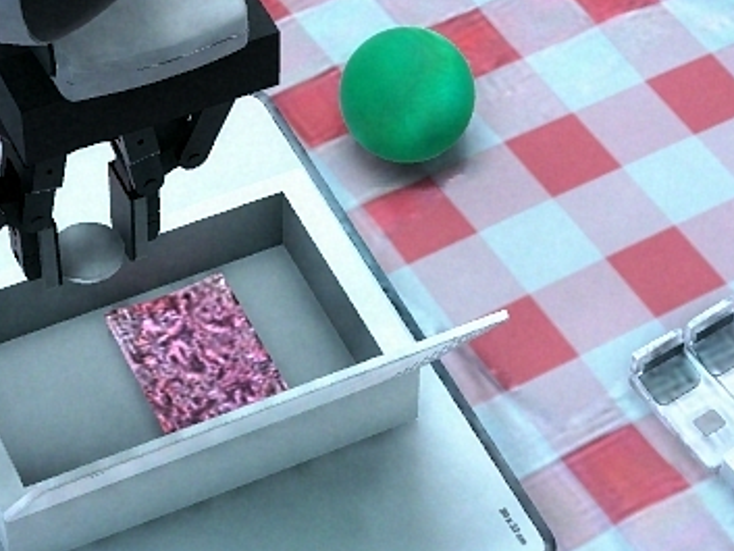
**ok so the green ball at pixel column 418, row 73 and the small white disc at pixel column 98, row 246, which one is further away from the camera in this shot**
It would be the green ball.

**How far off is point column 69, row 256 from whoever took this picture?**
Close to 40.9 inches.

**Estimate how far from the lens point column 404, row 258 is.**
Around 48.3 inches.

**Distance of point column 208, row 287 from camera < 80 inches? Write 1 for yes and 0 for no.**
1

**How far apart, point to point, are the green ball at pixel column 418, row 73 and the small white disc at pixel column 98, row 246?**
Somewhere around 9.1 inches.

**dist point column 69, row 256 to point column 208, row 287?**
Looks like 6.5 inches.

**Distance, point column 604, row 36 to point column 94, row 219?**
The distance is about 10.7 inches.

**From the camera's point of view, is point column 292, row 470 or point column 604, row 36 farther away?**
Point column 604, row 36 sits farther back.

